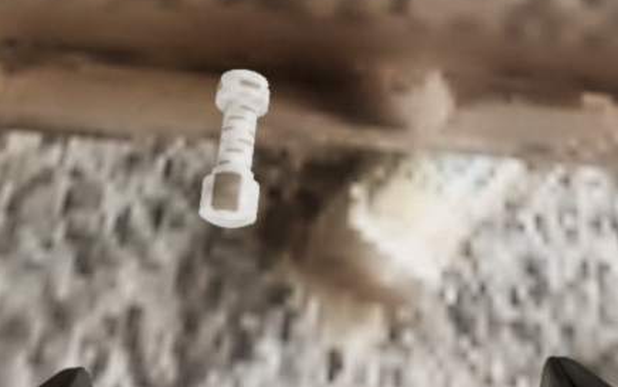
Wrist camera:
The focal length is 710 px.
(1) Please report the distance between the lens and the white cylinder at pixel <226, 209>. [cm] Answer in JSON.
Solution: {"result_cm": 23.1}
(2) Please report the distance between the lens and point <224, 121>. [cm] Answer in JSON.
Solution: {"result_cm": 24.8}
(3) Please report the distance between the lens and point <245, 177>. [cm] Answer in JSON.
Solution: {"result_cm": 23.5}
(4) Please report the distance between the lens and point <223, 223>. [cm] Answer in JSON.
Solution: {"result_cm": 24.0}
